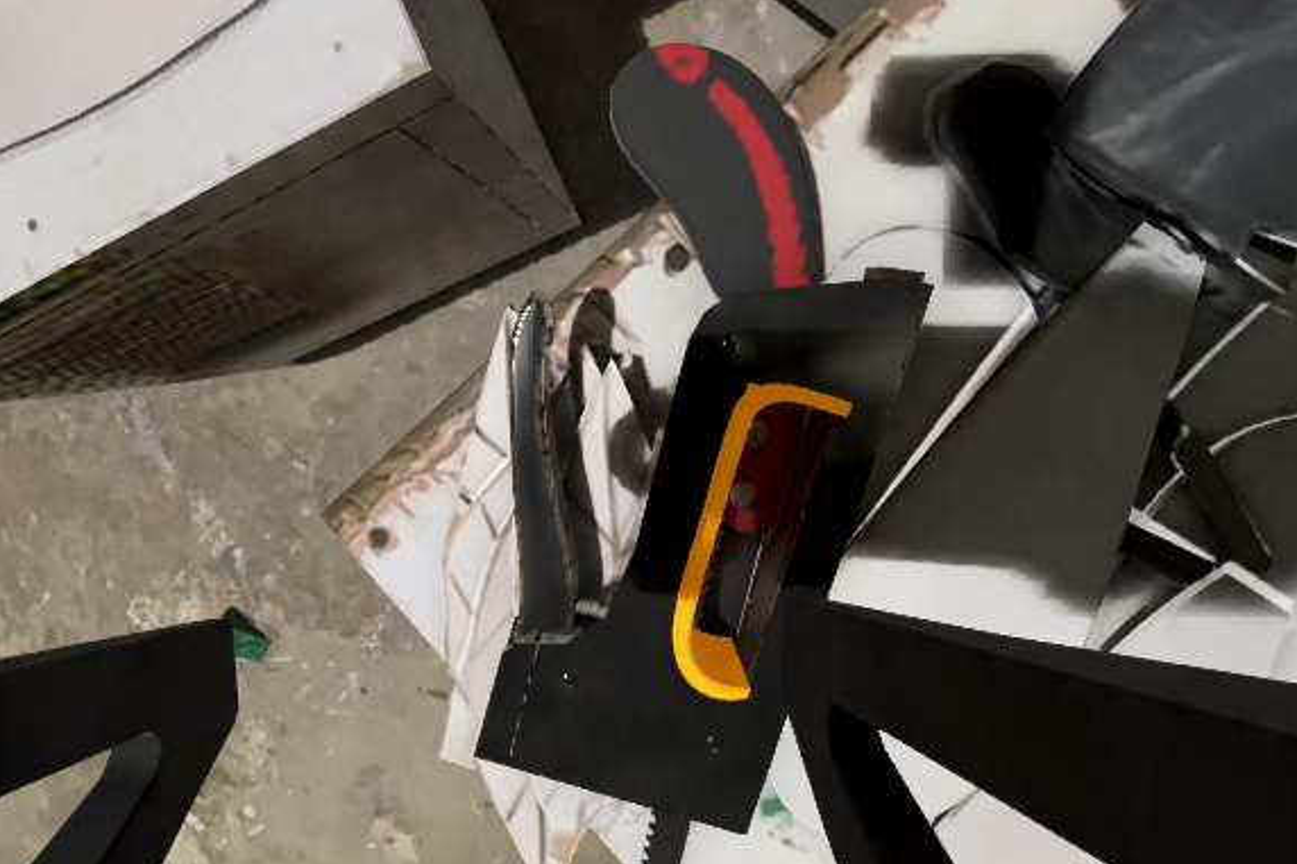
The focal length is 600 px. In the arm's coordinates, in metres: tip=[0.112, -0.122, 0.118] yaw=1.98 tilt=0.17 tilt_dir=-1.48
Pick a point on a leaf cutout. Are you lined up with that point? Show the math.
Leaf cutout: at (456, 572)
Where the gripper would land: (604, 472)
Gap right in the picture ≈ -0.051 m
Gap up in the picture ≈ -0.038 m
Picture right, in the arm's axes = (cos(yaw), sin(yaw)) = (cos(1.98), sin(1.98)) = (-0.398, 0.917)
Picture up, in the arm's axes = (-sin(yaw), cos(yaw)) = (-0.917, -0.398)
Move = gap right × picture right + gap up × picture up = -0.051 × (-0.398, 0.917) + (-0.038) × (-0.917, -0.398) = (0.055, -0.032) m
New position = tip + move = (0.112, -0.122) + (0.055, -0.032) = (0.167, -0.154) m
Length of the move = √(0.055² + (-0.032)²) = 0.064 m
Lined up (within 0.02 m)? 0.064 ≥ 0.02, so no
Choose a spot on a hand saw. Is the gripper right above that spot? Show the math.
Hand saw: at (708, 105)
Where the gripper would land: (604, 472)
Gap right in the picture ≈ 0.030 m
Gap up in the picture ≈ 0.106 m
Picture right, in the arm's axes = (cos(yaw), sin(yaw)) = (cos(1.98), sin(1.98)) = (-0.398, 0.917)
Picture up, in the arm's axes = (-sin(yaw), cos(yaw)) = (-0.917, -0.398)
Move = gap right × picture right + gap up × picture up = 0.030 × (-0.398, 0.917) + 0.106 × (-0.917, -0.398) = (-0.109, -0.015) m
New position = tip + move = (0.112, -0.122) + (-0.109, -0.015) = (0.003, -0.137) m
Length of the move = √((-0.109)² + (-0.015)²) = 0.110 m
Lined up (within 0.02 m)? 0.110 ≥ 0.02, so no
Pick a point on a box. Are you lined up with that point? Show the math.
Box: at (112, 259)
Where the gripper would land: (604, 472)
Gap right in the picture ≈ -0.192 m
Gap up in the picture ≈ 0.071 m
Picture right, in the arm's axes = (cos(yaw), sin(yaw)) = (cos(1.98), sin(1.98)) = (-0.398, 0.917)
Picture up, in the arm's axes = (-sin(yaw), cos(yaw)) = (-0.917, -0.398)
Move = gap right × picture right + gap up × picture up = -0.192 × (-0.398, 0.917) + 0.071 × (-0.917, -0.398) = (0.011, -0.204) m
New position = tip + move = (0.112, -0.122) + (0.011, -0.204) = (0.123, -0.326) m
Length of the move = √(0.011² + (-0.204)²) = 0.204 m
Lined up (within 0.02 m)? 0.204 ≥ 0.02, so no
